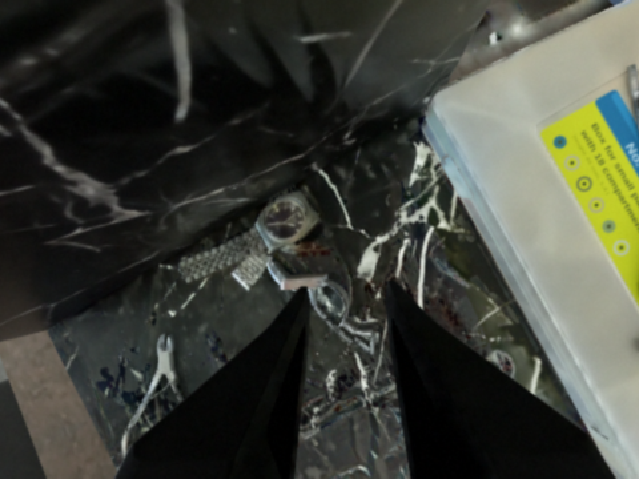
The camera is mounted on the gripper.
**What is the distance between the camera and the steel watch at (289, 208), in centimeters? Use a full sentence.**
The z-distance from the camera to the steel watch at (289, 208) is 20.9cm.

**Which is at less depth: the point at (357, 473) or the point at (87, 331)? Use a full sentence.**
In this photo, of the point at (357, 473) and the point at (87, 331), the one closer to the camera is the point at (357, 473).

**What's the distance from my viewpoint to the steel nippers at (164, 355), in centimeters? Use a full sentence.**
The distance between the lens and the steel nippers at (164, 355) is 22.5cm.

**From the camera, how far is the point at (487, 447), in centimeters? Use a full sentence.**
From the viewpoint of this photo, the point at (487, 447) is 4.3cm away.

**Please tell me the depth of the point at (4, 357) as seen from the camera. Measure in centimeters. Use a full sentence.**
The range from the camera to the point at (4, 357) is 25.7cm.

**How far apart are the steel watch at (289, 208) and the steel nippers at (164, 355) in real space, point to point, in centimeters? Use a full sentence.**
A straight line from the steel watch at (289, 208) to the steel nippers at (164, 355) would be 14.3cm long.

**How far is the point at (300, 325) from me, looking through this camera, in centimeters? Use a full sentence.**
In this image, the depth of the point at (300, 325) is roughly 10.0cm.

